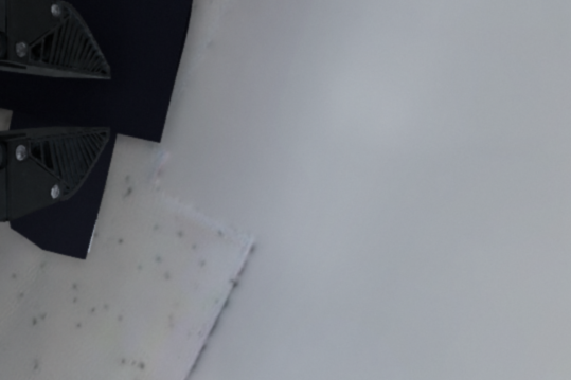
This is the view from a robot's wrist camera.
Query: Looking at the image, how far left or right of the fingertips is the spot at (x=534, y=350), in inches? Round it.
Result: right: 9
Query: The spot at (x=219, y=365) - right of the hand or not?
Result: Yes.
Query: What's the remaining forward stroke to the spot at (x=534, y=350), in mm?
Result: 49
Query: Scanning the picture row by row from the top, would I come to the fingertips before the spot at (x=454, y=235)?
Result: Yes.
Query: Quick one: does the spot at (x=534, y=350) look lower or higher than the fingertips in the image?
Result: Lower.
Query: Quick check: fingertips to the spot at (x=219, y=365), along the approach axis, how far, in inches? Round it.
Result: 1
